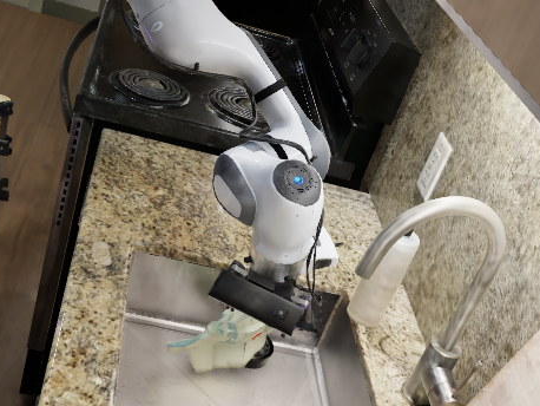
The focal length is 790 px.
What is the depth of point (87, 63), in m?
1.771
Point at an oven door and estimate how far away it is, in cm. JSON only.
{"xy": [44, 316], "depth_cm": 193.1}
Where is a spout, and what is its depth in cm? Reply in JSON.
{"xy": [495, 238], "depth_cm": 106.1}
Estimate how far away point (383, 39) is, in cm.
165.1
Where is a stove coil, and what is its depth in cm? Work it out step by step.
Location: (156, 91)
Opposite edges: (119, 74), (185, 96)
Apparent size = sqrt((185 - 119)^2 + (96 - 74)^2) = 70 px
Actual size: about 15.2 cm
Depth = focal length * actual size / apparent size = 790 * 15.2 / 70 = 171.5 cm
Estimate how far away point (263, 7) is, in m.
2.467
